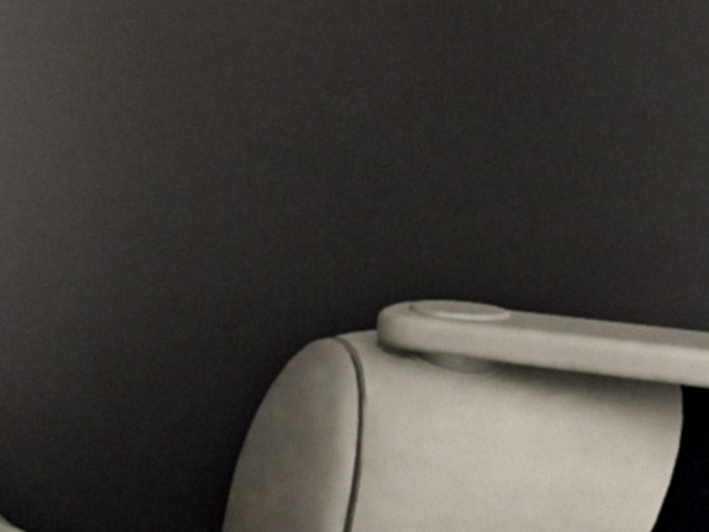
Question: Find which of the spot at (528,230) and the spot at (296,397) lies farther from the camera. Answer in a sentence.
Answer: Between the spot at (528,230) and the spot at (296,397), the object deeper in the scene is the spot at (528,230).

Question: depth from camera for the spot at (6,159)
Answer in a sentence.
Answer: The camera sees the spot at (6,159) at a depth of 212mm.

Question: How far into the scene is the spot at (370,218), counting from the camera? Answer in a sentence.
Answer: Relative to the camera, the spot at (370,218) sits at a depth of 235mm.

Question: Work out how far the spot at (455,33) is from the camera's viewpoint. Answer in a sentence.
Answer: The range from the camera to the spot at (455,33) is 236mm.

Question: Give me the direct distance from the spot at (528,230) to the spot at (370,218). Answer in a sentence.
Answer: The straight-line distance between the spot at (528,230) and the spot at (370,218) is 42mm.

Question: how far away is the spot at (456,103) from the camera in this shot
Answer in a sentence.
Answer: By my estimate, the spot at (456,103) is 238mm from the camera.

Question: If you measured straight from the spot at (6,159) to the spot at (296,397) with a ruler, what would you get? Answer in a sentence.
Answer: As the crow flies, the spot at (6,159) to the spot at (296,397) is 83mm.

